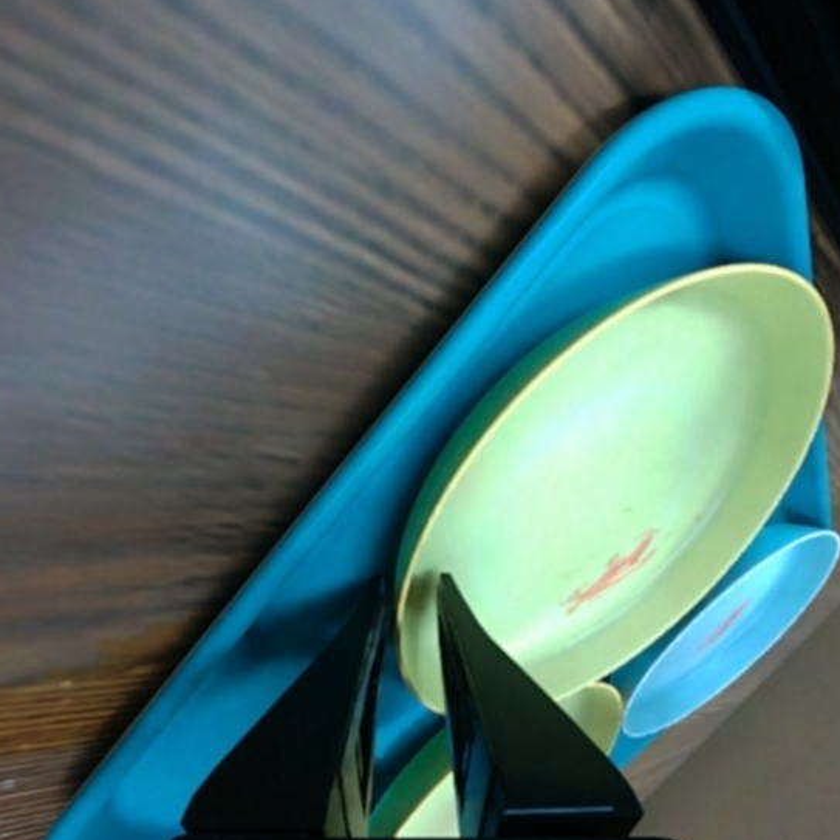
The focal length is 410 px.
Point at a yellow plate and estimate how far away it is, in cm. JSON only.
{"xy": [740, 361], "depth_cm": 15.1}
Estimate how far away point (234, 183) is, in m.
0.073
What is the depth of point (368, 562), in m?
0.129
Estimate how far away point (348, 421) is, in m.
0.106
